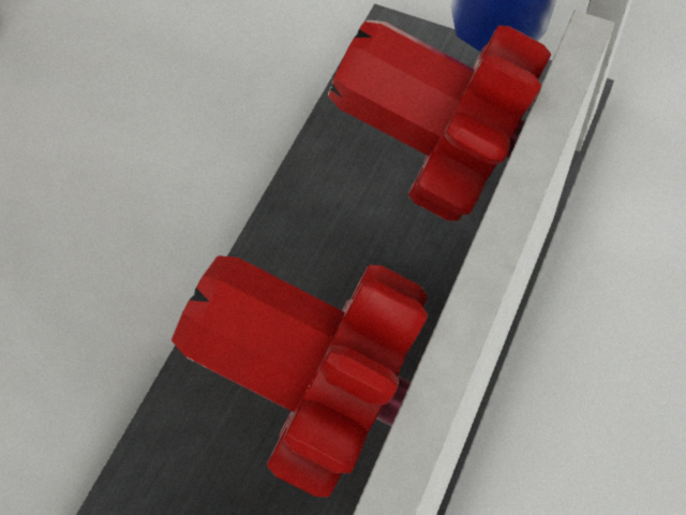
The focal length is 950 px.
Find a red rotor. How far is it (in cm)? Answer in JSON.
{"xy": [372, 72], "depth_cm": 21.4}
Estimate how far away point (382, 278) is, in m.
0.194
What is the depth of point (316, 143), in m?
0.311
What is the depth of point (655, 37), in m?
0.353
